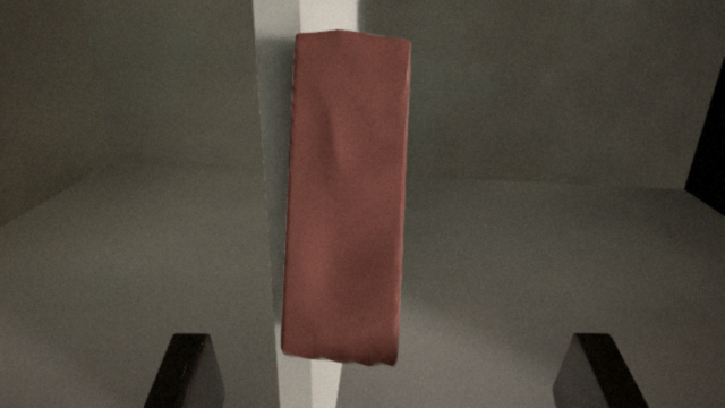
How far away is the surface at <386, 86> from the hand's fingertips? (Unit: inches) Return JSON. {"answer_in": 2.1}
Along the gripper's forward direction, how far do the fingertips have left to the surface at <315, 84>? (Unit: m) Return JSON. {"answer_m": 0.030}
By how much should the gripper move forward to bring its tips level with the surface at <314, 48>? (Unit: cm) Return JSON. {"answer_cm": 3.4}
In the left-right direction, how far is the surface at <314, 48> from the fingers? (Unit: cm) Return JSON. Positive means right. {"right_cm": -1.7}
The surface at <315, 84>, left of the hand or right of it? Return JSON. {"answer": "left"}
